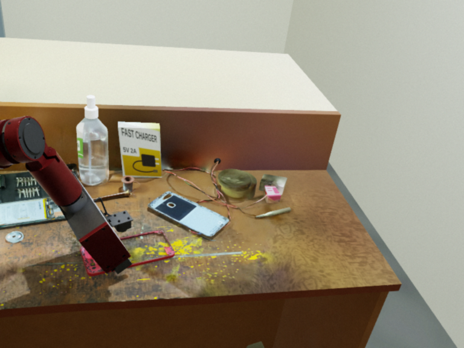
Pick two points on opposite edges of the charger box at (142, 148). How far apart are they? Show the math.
Real size: about 8.4 cm
Edges: (120, 149), (160, 148)
Size in pixels = sqrt((160 - 120)^2 + (149 - 148)^2) = 40 px
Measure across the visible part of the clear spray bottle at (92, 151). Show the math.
Real size: about 6.0 cm
Edges: (78, 152), (108, 150)
Size in pixels = sqrt((108 - 78)^2 + (152 - 150)^2) = 30 px
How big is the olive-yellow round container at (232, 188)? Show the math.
Real size: about 8.5 cm
Edges: (217, 179), (255, 189)
Size in pixels = sqrt((255 - 217)^2 + (189 - 179)^2) = 39 px
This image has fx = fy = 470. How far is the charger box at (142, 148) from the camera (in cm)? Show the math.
Depth = focal length * real size / size in pixels = 470 * 8.4 / 40 = 98.7 cm
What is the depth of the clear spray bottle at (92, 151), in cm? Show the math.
Depth = focal length * real size / size in pixels = 470 * 6.0 / 30 = 94.0 cm
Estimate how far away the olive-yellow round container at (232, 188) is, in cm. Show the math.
Depth = focal length * real size / size in pixels = 470 * 8.5 / 39 = 102.4 cm
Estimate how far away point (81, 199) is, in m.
0.668
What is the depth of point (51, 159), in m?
0.611
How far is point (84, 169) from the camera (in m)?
0.979
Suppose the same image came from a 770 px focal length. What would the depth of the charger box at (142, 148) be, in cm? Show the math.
Depth = focal length * real size / size in pixels = 770 * 8.4 / 40 = 161.7 cm
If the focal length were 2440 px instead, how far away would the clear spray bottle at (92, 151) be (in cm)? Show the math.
Depth = focal length * real size / size in pixels = 2440 * 6.0 / 30 = 488.0 cm
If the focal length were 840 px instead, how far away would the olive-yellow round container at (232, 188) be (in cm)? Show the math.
Depth = focal length * real size / size in pixels = 840 * 8.5 / 39 = 183.1 cm
